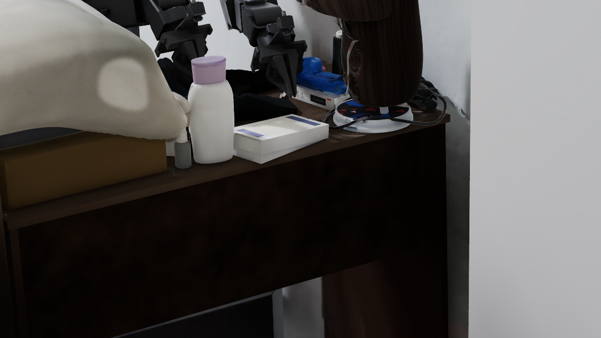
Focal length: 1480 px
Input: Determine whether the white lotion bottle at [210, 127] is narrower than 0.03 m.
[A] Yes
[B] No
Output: [B]
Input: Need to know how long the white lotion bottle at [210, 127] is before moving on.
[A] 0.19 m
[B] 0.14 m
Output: [A]
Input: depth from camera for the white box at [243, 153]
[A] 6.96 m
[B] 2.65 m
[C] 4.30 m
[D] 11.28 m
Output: [B]
